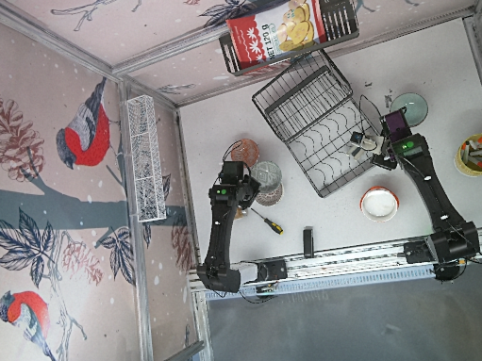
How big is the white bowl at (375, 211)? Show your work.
Physical size ≈ 10.8 cm
Edges: (364, 197), (395, 212)
Size in pixels = √((395 - 364)² + (212 - 197)²) = 34 px
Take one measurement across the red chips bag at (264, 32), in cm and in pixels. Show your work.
Physical size ≈ 26.6 cm
Edges: (233, 43), (320, 14)
Size in pixels = √((320 - 233)² + (43 - 14)²) = 92 px
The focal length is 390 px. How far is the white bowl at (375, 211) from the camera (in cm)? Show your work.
Distance = focal length · physical size / size in pixels = 390 · 10.8 / 34 = 123.9 cm
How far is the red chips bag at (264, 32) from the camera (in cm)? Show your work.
Distance = focal length · physical size / size in pixels = 390 · 26.6 / 92 = 112.8 cm
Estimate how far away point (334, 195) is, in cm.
141.7
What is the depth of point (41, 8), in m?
1.017
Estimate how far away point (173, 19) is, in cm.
116.9
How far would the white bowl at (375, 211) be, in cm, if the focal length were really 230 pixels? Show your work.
Distance = focal length · physical size / size in pixels = 230 · 10.8 / 34 = 73.1 cm
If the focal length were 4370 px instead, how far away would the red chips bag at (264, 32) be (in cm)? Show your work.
Distance = focal length · physical size / size in pixels = 4370 · 26.6 / 92 = 1263.5 cm
